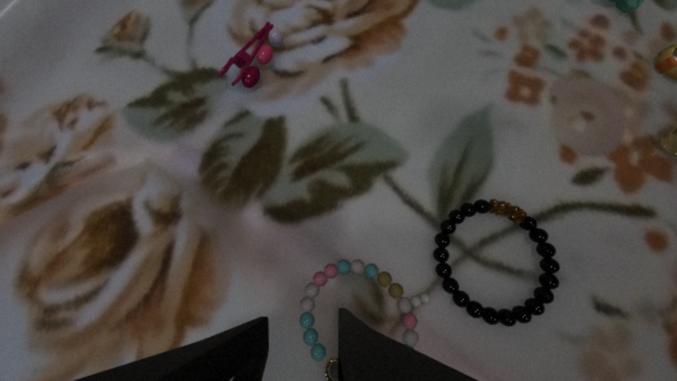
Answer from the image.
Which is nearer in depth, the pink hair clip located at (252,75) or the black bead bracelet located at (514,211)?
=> The black bead bracelet
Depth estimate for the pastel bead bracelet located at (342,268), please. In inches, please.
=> 5 inches
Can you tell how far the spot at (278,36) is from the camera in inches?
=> 6 inches
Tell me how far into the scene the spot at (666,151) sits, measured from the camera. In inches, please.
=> 6 inches
